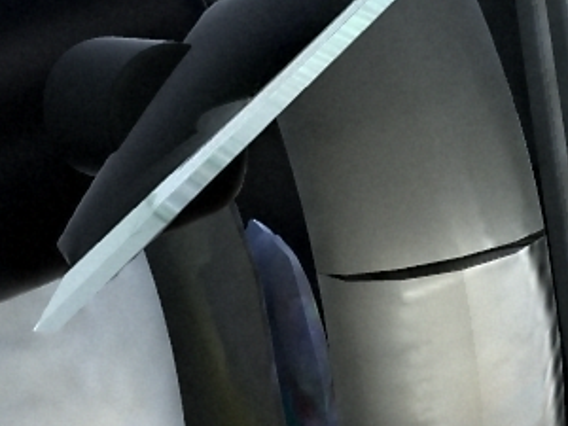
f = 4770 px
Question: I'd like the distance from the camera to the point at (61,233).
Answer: 47.7 cm.

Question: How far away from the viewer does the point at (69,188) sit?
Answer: 47.4 cm.

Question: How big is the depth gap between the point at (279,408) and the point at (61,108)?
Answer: 8.6 cm.

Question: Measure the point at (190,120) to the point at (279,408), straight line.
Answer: 11.2 cm.

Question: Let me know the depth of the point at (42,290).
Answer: 52.9 cm.

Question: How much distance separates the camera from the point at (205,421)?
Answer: 58.0 cm.

